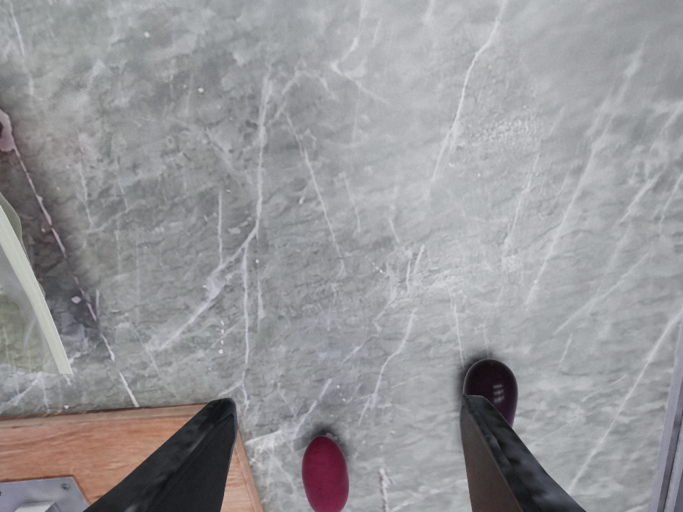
gripper approach offset of the dark red fake food at column 328, row 483 - 155 mm
gripper approach offset of pixel column 344, row 88 - 157 mm
gripper approach offset of pixel column 532, row 219 - 166 mm
gripper approach offset of pixel column 616, row 321 - 174 mm
the dark red fake food at column 328, row 483 L/R of the jaws - Left
